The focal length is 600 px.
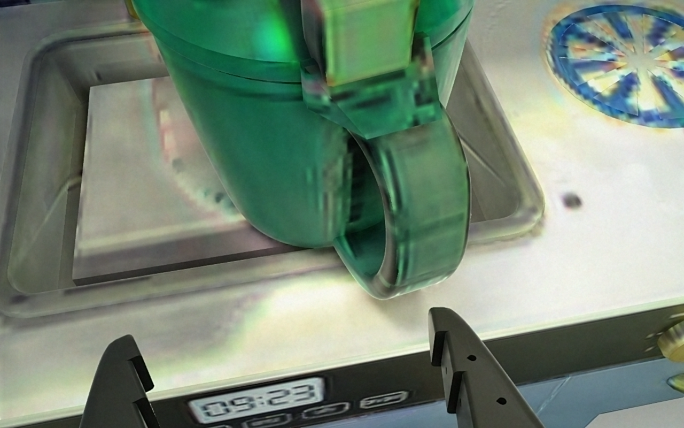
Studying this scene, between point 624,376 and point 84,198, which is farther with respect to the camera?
point 624,376

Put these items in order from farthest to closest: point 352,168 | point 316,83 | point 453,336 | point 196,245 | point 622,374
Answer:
point 622,374 > point 196,245 > point 352,168 > point 316,83 > point 453,336

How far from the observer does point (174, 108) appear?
0.934ft

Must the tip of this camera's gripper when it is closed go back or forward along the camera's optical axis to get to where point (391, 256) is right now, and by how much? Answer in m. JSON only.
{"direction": "forward", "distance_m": 0.044}

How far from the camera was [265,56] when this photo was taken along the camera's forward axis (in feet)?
0.47

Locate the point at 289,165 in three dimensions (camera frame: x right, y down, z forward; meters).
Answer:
(-0.016, -0.014, 0.179)

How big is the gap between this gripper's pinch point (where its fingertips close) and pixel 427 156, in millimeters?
49

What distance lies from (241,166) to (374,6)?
0.08 meters

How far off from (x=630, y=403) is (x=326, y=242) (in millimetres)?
223

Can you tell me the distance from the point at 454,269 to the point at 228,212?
0.10 metres

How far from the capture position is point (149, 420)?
0.11 metres

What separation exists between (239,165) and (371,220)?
0.06 meters

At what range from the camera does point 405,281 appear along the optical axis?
7.14 inches

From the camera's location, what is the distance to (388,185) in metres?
0.15

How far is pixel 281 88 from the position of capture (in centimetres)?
15.1

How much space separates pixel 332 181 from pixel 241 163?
0.03 meters

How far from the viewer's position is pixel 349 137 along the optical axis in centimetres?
16.9

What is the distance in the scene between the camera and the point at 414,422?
11.26 inches

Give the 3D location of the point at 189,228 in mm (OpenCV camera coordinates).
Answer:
(-62, 6, 244)

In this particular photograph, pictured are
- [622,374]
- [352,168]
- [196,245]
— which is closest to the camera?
[352,168]

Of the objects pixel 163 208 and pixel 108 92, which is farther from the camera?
pixel 108 92

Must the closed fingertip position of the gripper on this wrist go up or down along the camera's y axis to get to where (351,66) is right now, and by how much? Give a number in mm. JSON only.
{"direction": "up", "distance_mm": 55}

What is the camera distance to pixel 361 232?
22.2 cm

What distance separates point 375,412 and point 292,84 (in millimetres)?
167

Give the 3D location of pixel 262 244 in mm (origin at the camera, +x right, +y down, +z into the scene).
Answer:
(-32, 12, 240)

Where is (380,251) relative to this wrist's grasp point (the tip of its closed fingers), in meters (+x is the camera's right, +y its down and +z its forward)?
(0.011, -0.008, 0.088)

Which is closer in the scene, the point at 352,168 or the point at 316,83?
the point at 316,83
